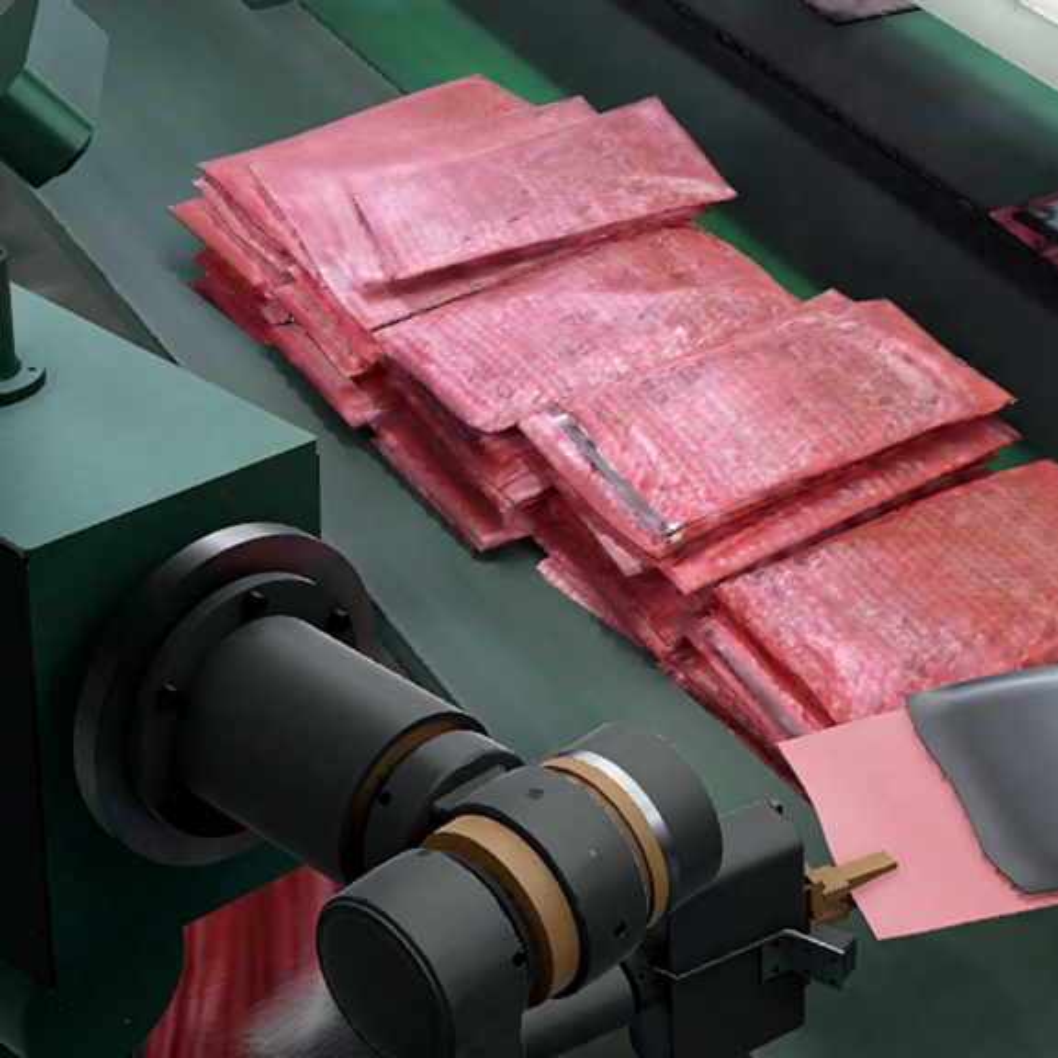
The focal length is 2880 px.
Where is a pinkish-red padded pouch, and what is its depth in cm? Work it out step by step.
Location: (787, 395)
Edge pixels: (600, 471), (941, 345)
Span in pixels = √((941 - 600)² + (471 - 345)²) = 364 px
Real span ≈ 28.1 cm
Distance from the camera = focal length × real span / span in pixels = 2880 × 28.1 / 364 = 222.3 cm
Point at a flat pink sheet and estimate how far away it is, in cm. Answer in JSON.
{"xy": [884, 798], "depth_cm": 167.0}
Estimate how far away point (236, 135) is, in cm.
281.0
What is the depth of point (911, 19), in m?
3.050
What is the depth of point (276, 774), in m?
1.256
